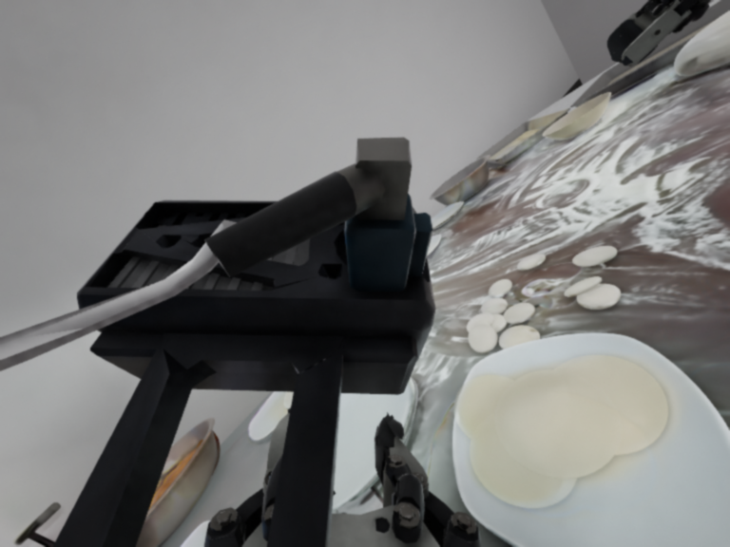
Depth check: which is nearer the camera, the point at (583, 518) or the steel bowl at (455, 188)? the point at (583, 518)
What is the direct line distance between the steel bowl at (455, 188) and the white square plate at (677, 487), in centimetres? 101.0 cm
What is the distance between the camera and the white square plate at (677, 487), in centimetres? 15.9 cm
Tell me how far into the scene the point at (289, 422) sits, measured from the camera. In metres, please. 0.038 m
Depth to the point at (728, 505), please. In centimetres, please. 13.9 cm
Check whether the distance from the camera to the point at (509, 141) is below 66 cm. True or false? false
